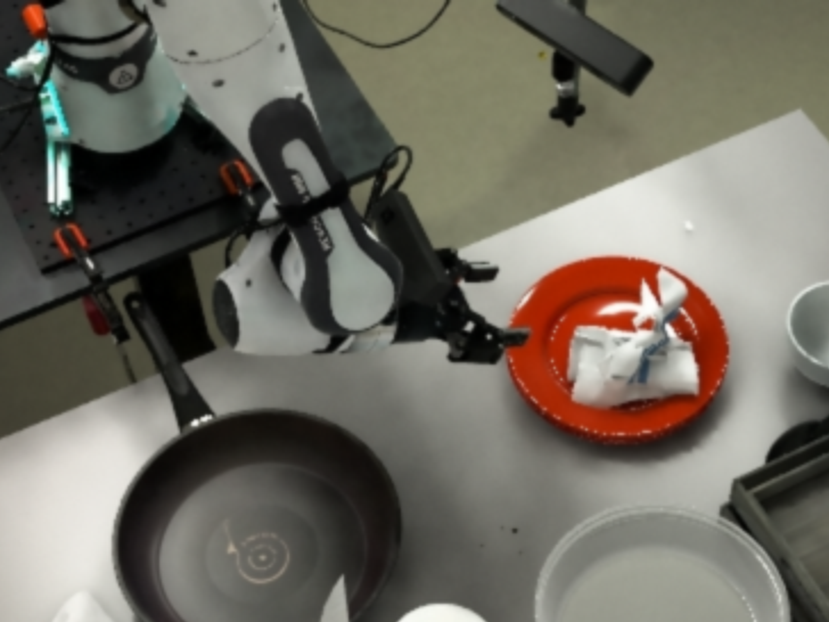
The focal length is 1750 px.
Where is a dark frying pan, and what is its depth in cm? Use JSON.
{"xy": [253, 582], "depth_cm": 190.8}
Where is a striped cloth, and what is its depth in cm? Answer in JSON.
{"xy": [618, 367], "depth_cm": 196.7}
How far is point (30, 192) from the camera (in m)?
2.049
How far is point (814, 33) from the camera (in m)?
3.684
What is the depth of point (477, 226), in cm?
339.2
